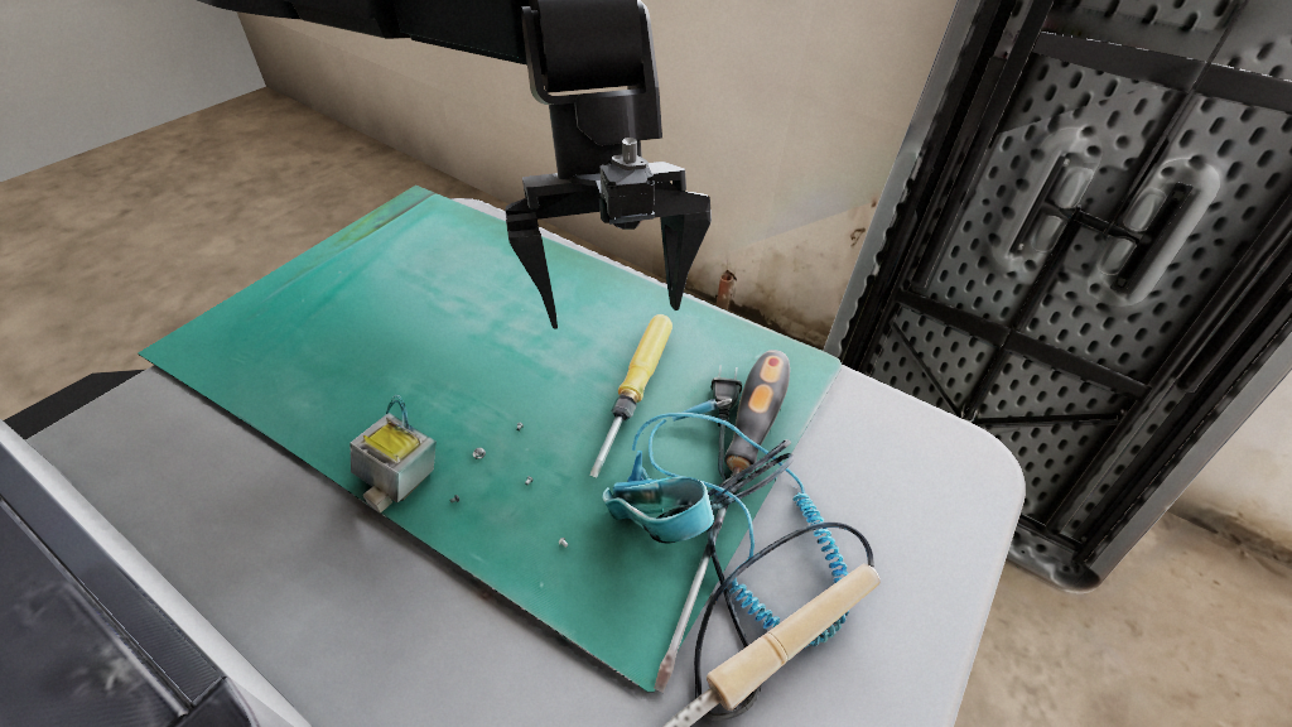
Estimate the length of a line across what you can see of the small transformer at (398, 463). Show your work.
True size ≈ 5.0 cm
Endpoints: (364, 431), (419, 482)
Size in the image = √((419 − 364)² + (482 − 431)²) = 75 px
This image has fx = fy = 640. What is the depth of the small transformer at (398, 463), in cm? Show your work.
Distance = focal length × true size ÷ size in the image = 640 × 5.0 ÷ 75 = 42.7 cm
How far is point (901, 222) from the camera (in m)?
1.066
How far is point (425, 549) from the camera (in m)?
0.410
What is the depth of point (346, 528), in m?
0.418
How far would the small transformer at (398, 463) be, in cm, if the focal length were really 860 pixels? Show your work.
Distance = focal length × true size ÷ size in the image = 860 × 5.0 ÷ 75 = 57.3 cm
